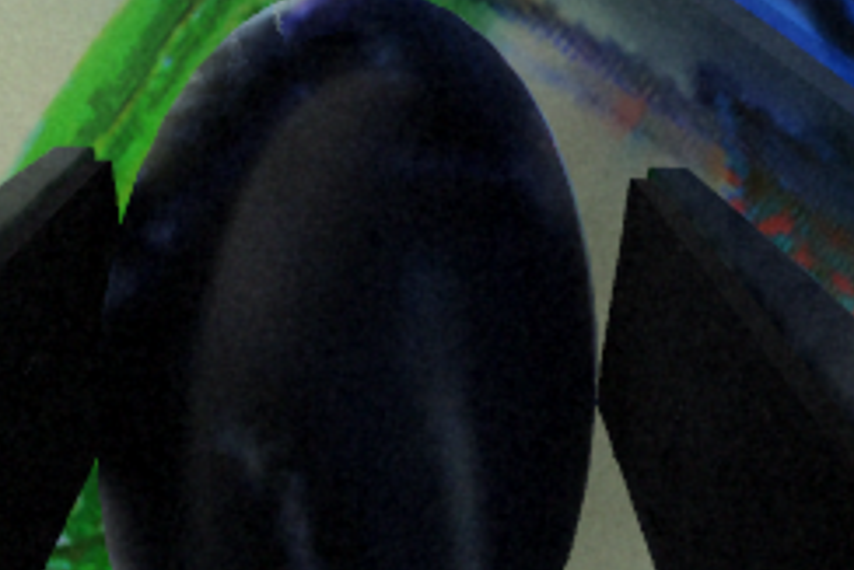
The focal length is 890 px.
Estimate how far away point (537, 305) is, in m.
0.068
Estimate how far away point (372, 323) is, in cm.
6.5
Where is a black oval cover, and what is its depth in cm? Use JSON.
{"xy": [355, 291], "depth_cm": 6.5}
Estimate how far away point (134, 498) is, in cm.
6.7
